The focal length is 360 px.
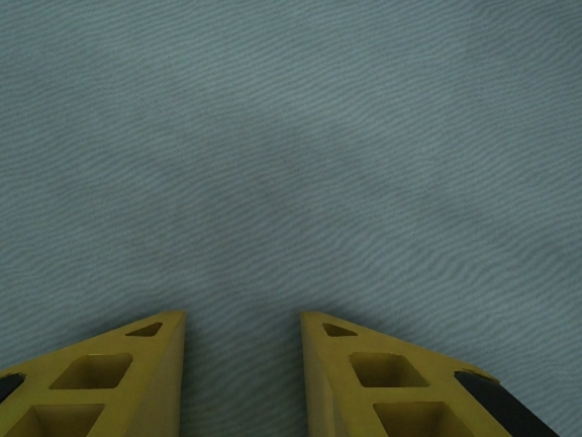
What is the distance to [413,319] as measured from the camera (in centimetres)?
8.8

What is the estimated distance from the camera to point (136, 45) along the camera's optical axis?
0.09 m

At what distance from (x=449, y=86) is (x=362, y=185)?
37mm

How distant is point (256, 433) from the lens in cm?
7.6

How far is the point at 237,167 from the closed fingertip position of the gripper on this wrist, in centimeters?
3.9

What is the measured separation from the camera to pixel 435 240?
0.10m

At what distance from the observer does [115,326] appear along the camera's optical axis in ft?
0.26

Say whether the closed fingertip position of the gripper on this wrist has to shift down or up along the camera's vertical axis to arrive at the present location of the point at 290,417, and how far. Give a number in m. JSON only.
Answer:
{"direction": "down", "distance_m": 0.017}

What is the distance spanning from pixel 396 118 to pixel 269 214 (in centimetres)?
4.2

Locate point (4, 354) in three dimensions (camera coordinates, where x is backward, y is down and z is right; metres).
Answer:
(-0.076, 0.031, -0.065)

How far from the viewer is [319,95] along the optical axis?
9.3cm

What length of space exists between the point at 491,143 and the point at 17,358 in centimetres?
12.8

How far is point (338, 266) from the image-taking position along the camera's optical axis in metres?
0.09

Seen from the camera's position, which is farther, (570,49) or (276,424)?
(570,49)

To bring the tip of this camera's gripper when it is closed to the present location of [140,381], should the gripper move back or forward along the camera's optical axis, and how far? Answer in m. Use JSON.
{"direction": "back", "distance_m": 0.037}

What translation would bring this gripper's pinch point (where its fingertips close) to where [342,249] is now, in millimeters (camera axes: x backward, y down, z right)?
(0, -18, 23)

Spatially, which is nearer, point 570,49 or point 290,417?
point 290,417

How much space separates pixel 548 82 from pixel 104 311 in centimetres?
12.6

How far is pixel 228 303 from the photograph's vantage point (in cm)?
8.4

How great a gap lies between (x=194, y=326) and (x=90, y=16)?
81 mm

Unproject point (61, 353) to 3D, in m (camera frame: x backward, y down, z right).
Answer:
(-0.059, 0.024, -0.041)

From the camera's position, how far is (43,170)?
8.0 cm

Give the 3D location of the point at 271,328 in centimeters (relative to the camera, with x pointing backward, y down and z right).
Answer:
(-8.3, 2.5, -0.5)

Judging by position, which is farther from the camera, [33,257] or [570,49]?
[570,49]
